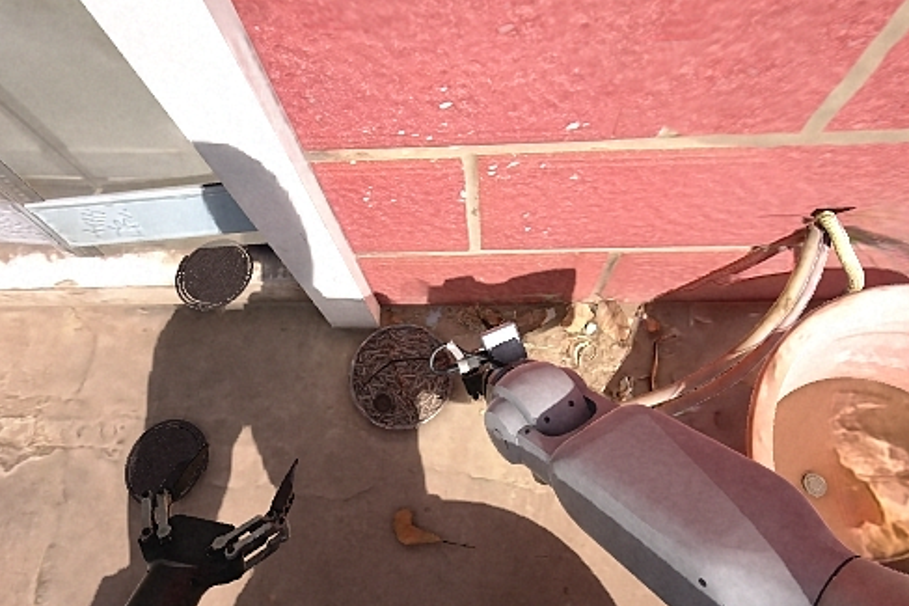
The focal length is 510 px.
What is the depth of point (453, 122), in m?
0.463
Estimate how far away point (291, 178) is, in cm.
48.4
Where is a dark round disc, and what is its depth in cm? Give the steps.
Position in the image: (220, 280)
Opposite edges: (175, 280), (251, 275)
Apparent span = sqrt((251 - 175)^2 + (280 - 275)^2) = 76 px
Physical span: about 12.3 cm
Depth = focal length * physical span / apparent span = 510 * 12.3 / 76 = 82.5 cm
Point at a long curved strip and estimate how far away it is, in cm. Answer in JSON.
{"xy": [803, 276], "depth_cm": 59.5}
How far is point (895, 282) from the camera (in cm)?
74.7
